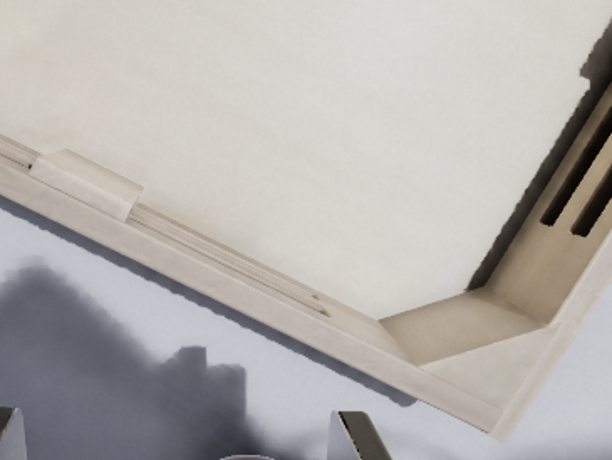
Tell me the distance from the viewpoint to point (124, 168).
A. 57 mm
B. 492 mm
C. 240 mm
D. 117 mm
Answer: C. 240 mm
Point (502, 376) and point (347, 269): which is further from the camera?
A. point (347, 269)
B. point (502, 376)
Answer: A. point (347, 269)
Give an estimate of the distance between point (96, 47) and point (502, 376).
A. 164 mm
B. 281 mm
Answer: A. 164 mm
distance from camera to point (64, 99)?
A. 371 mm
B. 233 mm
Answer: B. 233 mm
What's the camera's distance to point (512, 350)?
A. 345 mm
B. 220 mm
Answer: B. 220 mm
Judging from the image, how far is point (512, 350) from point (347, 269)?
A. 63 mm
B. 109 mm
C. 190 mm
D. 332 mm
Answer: A. 63 mm
